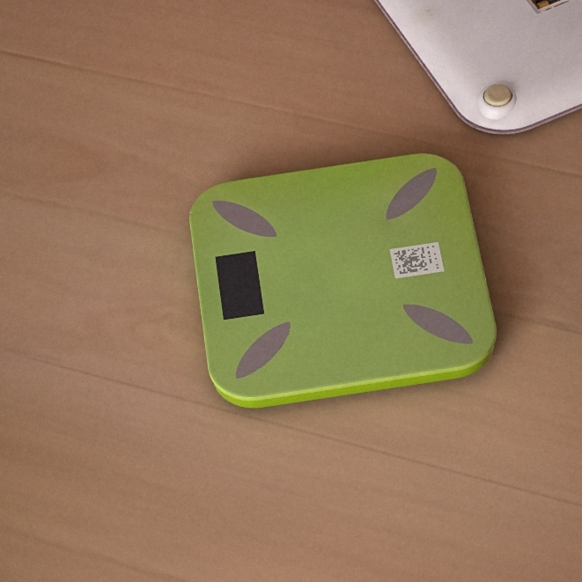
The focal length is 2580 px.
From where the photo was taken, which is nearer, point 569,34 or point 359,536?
point 359,536

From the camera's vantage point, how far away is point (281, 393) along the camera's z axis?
2.22 metres

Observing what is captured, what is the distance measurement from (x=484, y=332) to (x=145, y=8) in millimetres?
555

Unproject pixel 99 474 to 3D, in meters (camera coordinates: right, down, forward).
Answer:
(-0.165, 0.157, 2.212)

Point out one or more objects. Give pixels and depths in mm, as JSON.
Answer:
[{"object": "green bathroom scale", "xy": [367, 240], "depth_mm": 2319}]

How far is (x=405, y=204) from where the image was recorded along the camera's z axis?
7.683 feet

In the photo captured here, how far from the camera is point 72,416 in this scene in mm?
2254

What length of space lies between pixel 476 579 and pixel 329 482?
0.520 feet

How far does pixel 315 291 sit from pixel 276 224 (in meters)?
0.09

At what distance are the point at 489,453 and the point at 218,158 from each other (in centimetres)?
42.9

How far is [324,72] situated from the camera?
8.177 feet

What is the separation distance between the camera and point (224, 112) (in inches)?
97.27

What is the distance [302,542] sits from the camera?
214.9 cm

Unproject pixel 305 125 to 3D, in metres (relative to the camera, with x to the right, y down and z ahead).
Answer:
(0.014, -0.157, 2.450)

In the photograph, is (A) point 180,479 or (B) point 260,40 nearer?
(A) point 180,479

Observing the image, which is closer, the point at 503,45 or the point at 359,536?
the point at 359,536

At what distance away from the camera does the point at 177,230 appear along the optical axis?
238.1 centimetres

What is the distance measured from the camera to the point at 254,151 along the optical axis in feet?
7.99
